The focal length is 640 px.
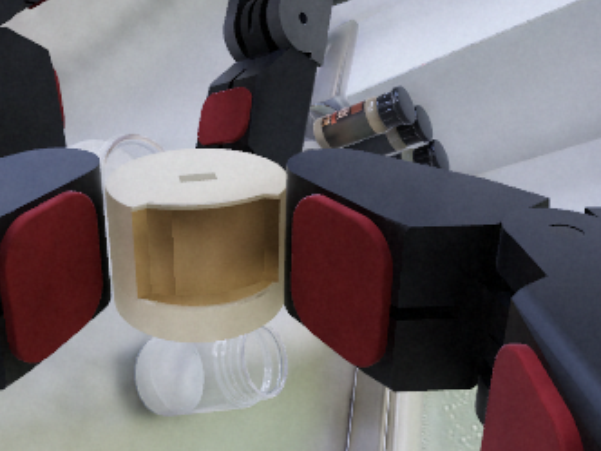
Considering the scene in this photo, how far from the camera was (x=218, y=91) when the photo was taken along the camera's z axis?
0.31 meters

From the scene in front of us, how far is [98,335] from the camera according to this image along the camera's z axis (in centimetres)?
40.9

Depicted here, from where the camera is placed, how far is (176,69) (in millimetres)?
545

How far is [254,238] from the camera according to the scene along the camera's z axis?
156 mm

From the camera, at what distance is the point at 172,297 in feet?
0.51

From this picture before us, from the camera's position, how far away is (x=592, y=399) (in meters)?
0.08

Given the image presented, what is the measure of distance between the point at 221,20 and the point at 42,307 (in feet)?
1.77

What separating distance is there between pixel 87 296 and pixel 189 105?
0.42 m

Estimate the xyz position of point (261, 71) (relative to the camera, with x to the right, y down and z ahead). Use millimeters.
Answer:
(-19, -72, 294)

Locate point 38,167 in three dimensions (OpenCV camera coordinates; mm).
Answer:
(-62, -14, 146)

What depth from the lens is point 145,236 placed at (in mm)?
149

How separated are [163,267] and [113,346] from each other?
0.29 meters

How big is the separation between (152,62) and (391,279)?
0.44 m

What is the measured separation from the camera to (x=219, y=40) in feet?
2.02

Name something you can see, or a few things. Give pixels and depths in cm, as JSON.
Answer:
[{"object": "black lid spice jar", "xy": [346, 133], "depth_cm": 67.0}, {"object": "beige cap", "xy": [160, 207], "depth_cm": 14.6}]
